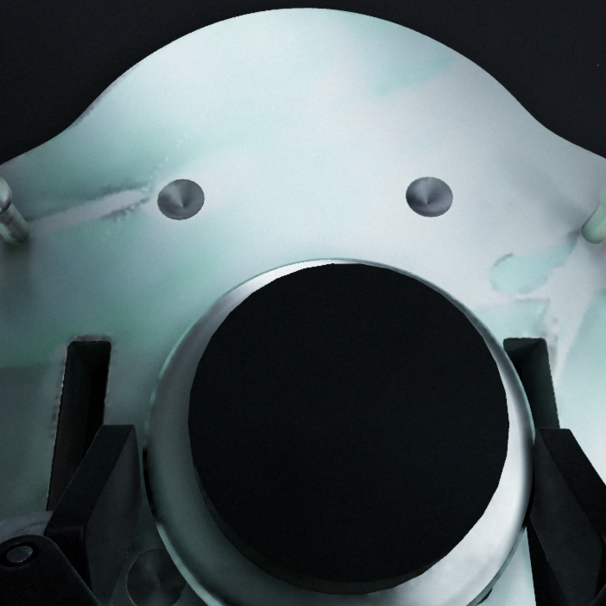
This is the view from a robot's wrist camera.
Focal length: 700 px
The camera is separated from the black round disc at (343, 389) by 5.3 inches.
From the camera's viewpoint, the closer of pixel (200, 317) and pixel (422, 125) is pixel (200, 317).
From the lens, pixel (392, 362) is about 5.4 inches away.
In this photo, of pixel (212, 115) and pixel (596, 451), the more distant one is pixel (212, 115).
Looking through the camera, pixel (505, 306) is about 7.2 inches away.
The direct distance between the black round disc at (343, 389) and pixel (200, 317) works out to 1.7 inches.
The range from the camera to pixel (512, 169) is 7.9 inches.
